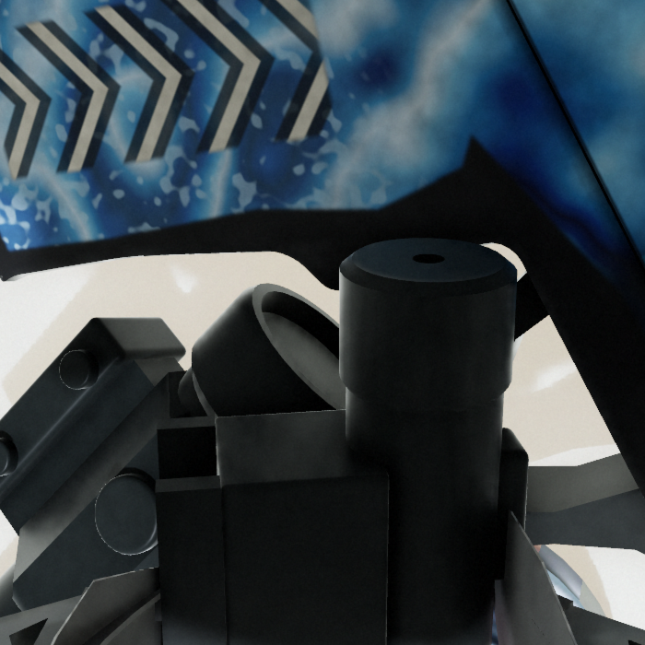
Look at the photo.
What distance is there between the spot at 31,252 and the spot at 245,154? I need it in mm. -> 38 mm
Estimate the true distance between the spot at 94,491 and the spot at 24,229. I need it in mm. -> 36 mm
Would the spot at 94,491 be farther from the viewpoint than the spot at 488,52? Yes or no? -> Yes
